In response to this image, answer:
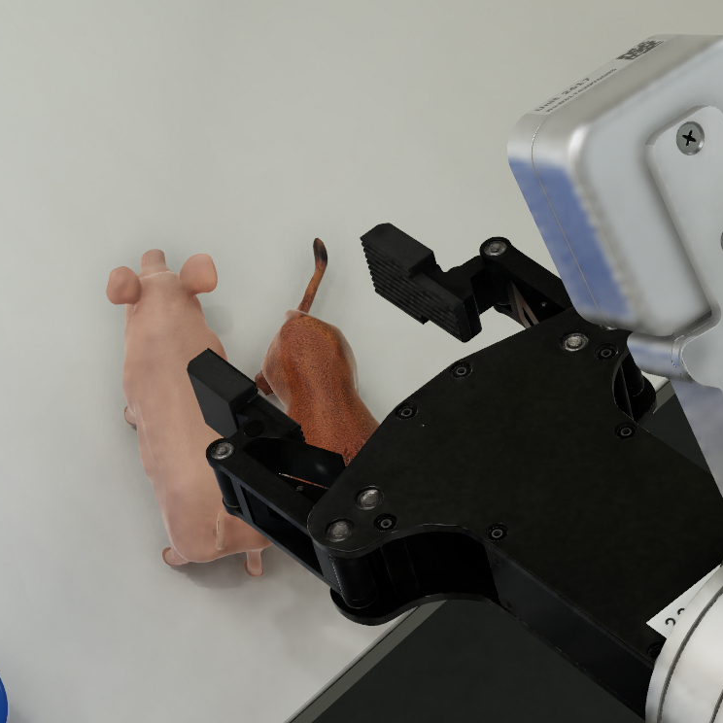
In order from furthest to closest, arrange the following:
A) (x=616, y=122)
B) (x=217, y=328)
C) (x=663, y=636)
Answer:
(x=217, y=328) → (x=663, y=636) → (x=616, y=122)

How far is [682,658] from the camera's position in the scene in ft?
1.857

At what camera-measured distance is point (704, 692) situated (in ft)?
1.844

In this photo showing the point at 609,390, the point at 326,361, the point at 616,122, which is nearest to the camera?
the point at 616,122

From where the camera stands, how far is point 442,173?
87.7 centimetres

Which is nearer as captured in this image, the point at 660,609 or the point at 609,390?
the point at 660,609

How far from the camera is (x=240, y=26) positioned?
89.1 centimetres

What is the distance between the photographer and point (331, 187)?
0.872 m

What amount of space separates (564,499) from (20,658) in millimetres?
242

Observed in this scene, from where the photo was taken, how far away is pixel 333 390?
0.791 metres

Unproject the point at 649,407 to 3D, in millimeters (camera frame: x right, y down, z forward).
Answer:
(65, 10, 659)

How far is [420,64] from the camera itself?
2.925 ft

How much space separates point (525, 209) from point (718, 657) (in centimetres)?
33.1

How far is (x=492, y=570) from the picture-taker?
2.031 feet

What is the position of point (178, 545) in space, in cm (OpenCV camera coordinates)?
(-4.9, 4.9, 78.6)

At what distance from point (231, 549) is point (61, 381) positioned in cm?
8.7

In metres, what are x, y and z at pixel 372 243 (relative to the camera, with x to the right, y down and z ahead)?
(0.003, -0.028, 0.689)

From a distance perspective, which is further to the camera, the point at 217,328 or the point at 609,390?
the point at 217,328

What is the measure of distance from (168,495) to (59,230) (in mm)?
112

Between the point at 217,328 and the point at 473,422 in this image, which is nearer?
the point at 473,422

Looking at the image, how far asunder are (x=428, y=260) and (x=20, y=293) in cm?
20.3

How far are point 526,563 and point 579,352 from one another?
0.199ft

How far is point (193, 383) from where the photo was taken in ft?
2.208
